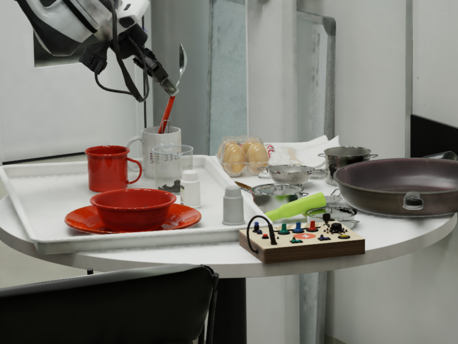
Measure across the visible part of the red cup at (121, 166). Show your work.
Real size ≈ 10.7 cm
Opposite edges: (87, 170), (141, 164)
Size in the image = sqrt((141 - 87)^2 + (170 - 164)^2) = 54 px
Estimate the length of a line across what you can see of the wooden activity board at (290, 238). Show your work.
Real size ≈ 22.5 cm
Opposite edges: (239, 240), (361, 236)
Size in the image = sqrt((361 - 239)^2 + (240 - 236)^2) = 122 px
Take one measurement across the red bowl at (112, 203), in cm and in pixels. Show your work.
Real size ≈ 13.6 cm
Opposite edges: (96, 210), (169, 210)
Size in the image = 169 - 96 = 73 px
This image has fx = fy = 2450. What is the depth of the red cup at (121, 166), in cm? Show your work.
Distance = focal length * real size / size in the image = 2450 * 10.7 / 54 = 485.5 cm
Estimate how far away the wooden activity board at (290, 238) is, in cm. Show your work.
Distance = focal length * real size / size in the image = 2450 * 22.5 / 122 = 451.8 cm
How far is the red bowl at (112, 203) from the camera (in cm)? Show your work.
Distance = focal length * real size / size in the image = 2450 * 13.6 / 73 = 456.4 cm
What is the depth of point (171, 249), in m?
4.491
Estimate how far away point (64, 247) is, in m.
4.462
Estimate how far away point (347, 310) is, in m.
6.109
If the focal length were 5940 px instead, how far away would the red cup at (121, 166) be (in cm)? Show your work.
Distance = focal length * real size / size in the image = 5940 * 10.7 / 54 = 1177.0 cm
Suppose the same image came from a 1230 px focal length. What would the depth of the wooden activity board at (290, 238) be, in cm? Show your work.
Distance = focal length * real size / size in the image = 1230 * 22.5 / 122 = 226.8 cm
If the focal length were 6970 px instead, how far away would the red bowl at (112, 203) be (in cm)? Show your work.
Distance = focal length * real size / size in the image = 6970 * 13.6 / 73 = 1298.5 cm
